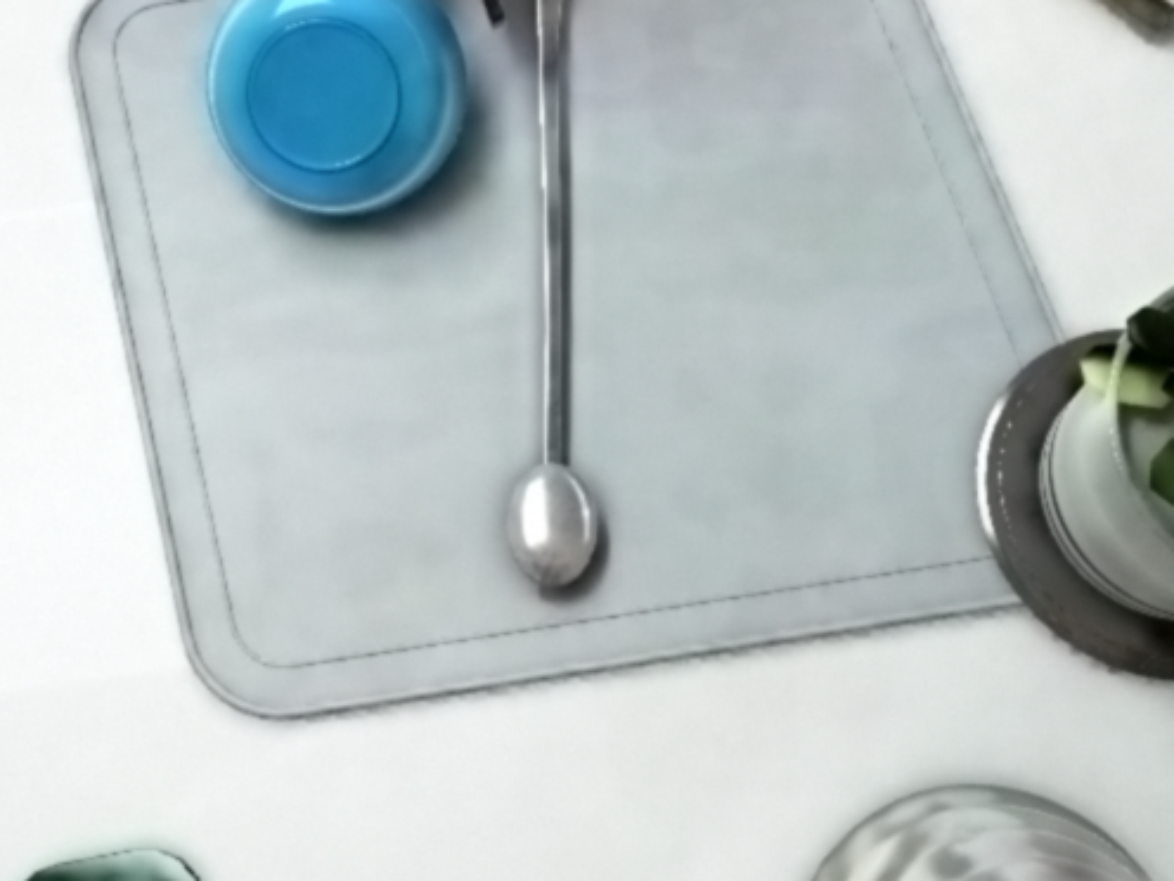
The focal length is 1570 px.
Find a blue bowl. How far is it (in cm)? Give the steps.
Pixel: (344, 31)
Edge pixels: (206, 84), (466, 84)
Apparent span = 466 - 206 = 260 px
True span: about 11.3 cm
Distance = focal length * true span / apparent span = 1570 * 11.3 / 260 = 68.2 cm
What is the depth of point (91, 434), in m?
0.694
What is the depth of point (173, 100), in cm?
74.4
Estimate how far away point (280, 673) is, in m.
0.650
